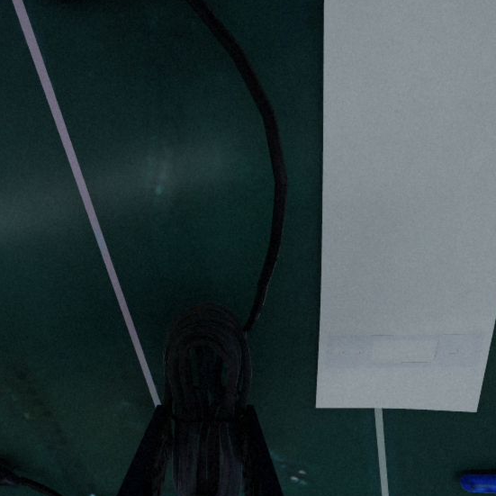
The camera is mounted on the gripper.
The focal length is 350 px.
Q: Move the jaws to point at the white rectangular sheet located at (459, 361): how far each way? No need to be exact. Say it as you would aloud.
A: fourteen centimetres to the right, then three centimetres up
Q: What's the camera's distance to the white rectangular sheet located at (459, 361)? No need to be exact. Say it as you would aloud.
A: twenty centimetres
